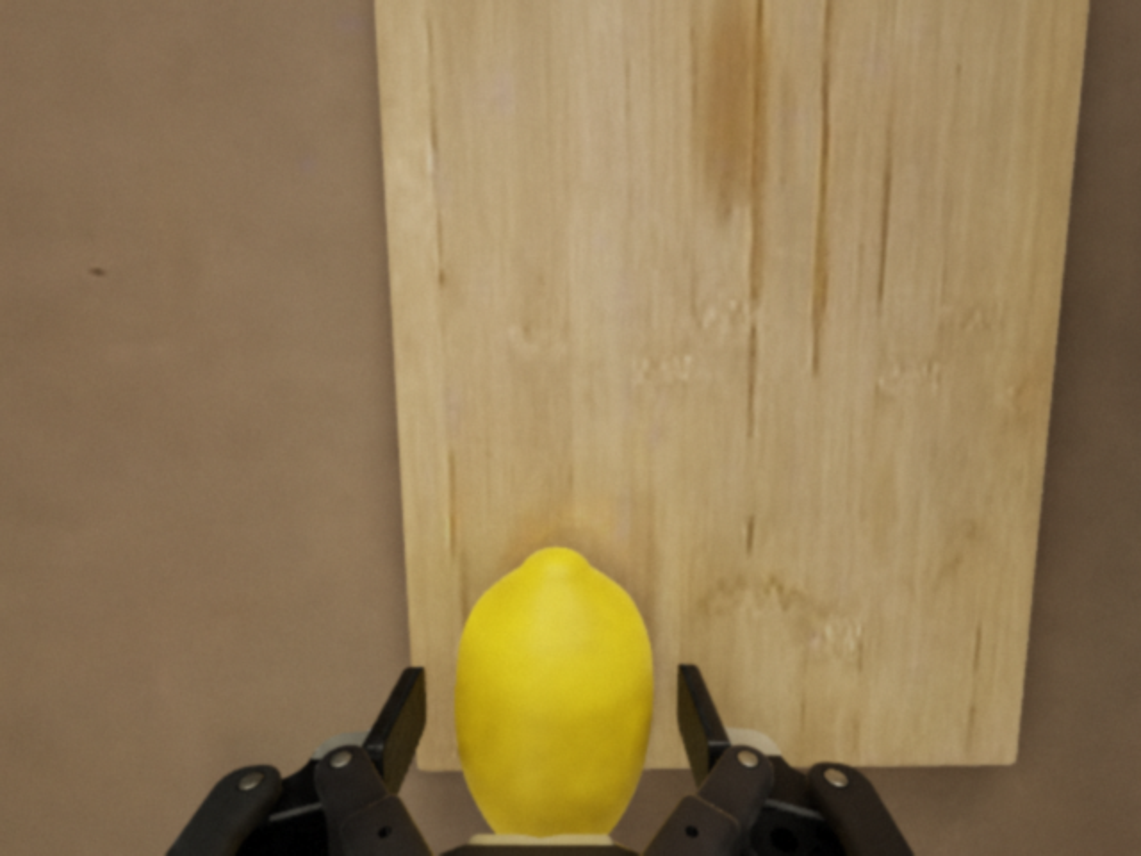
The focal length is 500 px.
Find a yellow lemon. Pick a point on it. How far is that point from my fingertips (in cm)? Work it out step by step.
Where the fingertips would meet: at (553, 669), depth ≈ 17.9 cm
Yellow lemon: at (517, 737), depth ≈ 12.7 cm
Ahead = object depth - fingertip depth = 12.7 - 17.9 = -5.2 cm
Right of the fingertips ≈ -0.7 cm
Down from the fingertips ≈ -0.8 cm
Straight-line distance = √(ahead² + right² + down²) = √((-5.2)² + (-0.7)² + (-0.8)²) = 5.3 cm
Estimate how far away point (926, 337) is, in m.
0.178
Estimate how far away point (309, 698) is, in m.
0.210
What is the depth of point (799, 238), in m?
0.174
